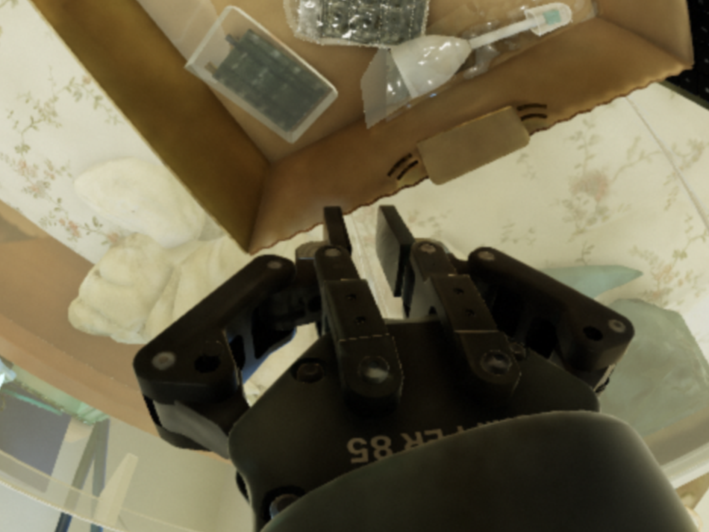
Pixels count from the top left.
> Estimate how far from the lens the spot at pixel (324, 122) is. Answer in a sentence.
The depth of the spot at pixel (324, 122) is 277 mm.
> Give me the depth of the spot at pixel (671, 58). Answer in a sentence.
The distance between the camera and the spot at pixel (671, 58) comes out to 166 mm.
> Which sits in front relative to the camera, the spot at pixel (408, 112) or the spot at pixel (564, 403)? Answer in a sentence.
The nearer to the camera, of the spot at pixel (408, 112) and the spot at pixel (564, 403), is the spot at pixel (564, 403).
> How far does the spot at pixel (190, 388) lie from the point of view of this shot? Answer in a sentence.
From the lens, the spot at pixel (190, 388) is about 80 mm away.
> Does the spot at pixel (305, 426) appear closer to the camera than the spot at pixel (337, 75) in this picture? Write 1 for yes and 0 for no.
1
> Can you measure the spot at pixel (671, 58) to the spot at pixel (305, 426)? Answer in a sentence.
The direct distance between the spot at pixel (671, 58) and the spot at pixel (305, 426) works out to 255 mm.
